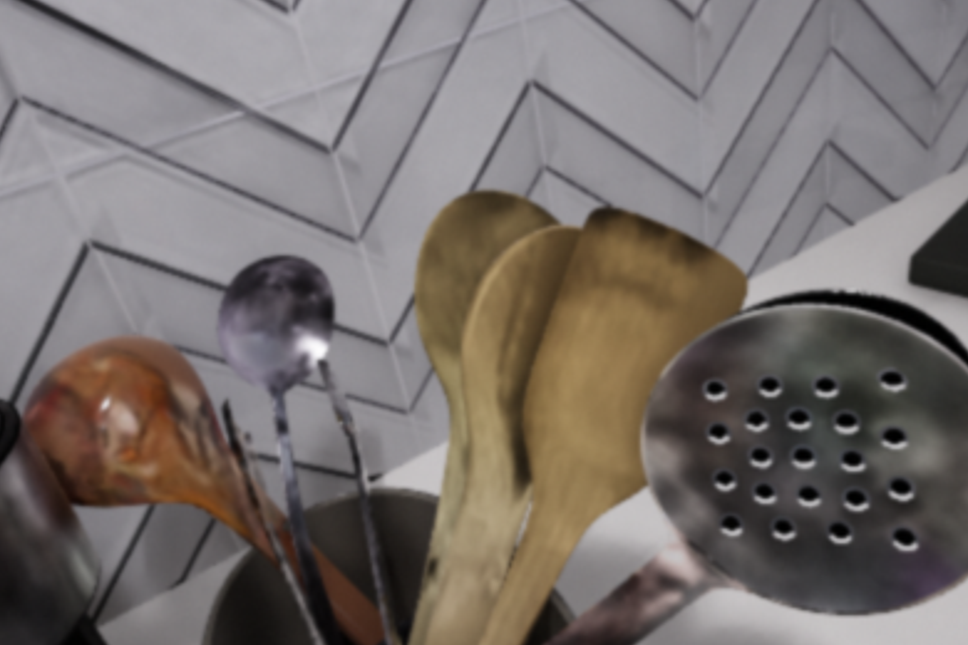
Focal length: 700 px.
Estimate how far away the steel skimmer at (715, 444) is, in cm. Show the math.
Actual size ~ 7.4 cm
Edges: (686, 344), (760, 597)
Apparent size = sqrt((760 - 686)**2 + (597 - 344)**2) = 264 px
Distance from the camera = focal length * actual size / apparent size = 700 * 7.4 / 264 = 19.6 cm
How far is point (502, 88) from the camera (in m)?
0.47
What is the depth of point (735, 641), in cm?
37.0
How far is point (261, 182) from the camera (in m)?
0.42
